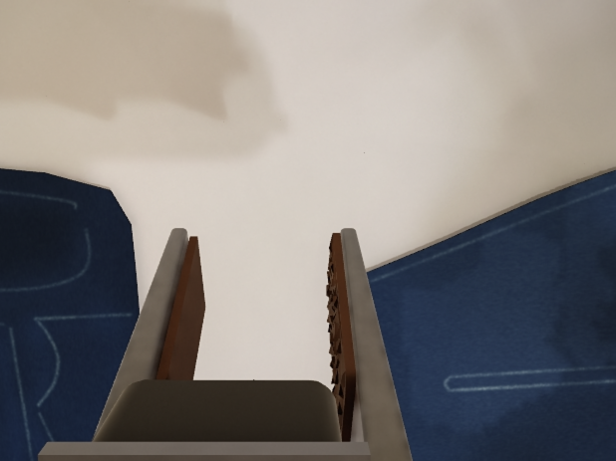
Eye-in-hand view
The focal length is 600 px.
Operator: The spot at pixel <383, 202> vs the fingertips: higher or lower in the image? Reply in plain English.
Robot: In the image, the spot at pixel <383, 202> appears higher than the fingertips.
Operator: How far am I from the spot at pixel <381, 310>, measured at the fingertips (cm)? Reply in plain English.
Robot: Measured at the fingertips, my distance to the spot at pixel <381, 310> is 10 cm.
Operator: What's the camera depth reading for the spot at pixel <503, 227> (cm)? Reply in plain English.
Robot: The estimated depth of the spot at pixel <503, 227> from the camera is 24 cm.
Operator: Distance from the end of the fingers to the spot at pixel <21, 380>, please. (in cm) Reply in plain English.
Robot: Right now, the spot at pixel <21, 380> is 15 cm from the gripper tips.
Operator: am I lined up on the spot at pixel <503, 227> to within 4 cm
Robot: Nope
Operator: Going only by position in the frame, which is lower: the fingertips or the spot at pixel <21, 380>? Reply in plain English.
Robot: In the frame, the spot at pixel <21, 380> appears lower than the fingertips.
